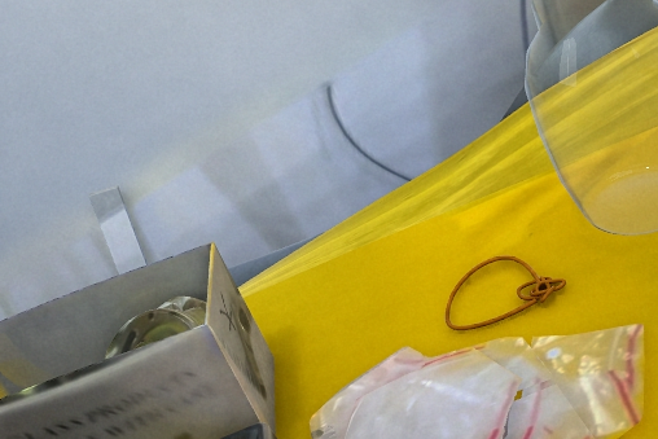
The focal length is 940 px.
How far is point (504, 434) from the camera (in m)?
0.526
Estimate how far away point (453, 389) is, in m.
0.566
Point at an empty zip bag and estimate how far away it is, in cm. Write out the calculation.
Location: (599, 389)
Endpoints: (545, 381), (643, 381)
Size in the image = 643 − 545 = 98 px
True size ≈ 5.8 cm
Depth = focal length × true size / size in the image = 940 × 5.8 / 98 = 55.6 cm
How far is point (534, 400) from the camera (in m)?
0.549
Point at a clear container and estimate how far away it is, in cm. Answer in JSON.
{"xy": [649, 127], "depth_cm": 60.7}
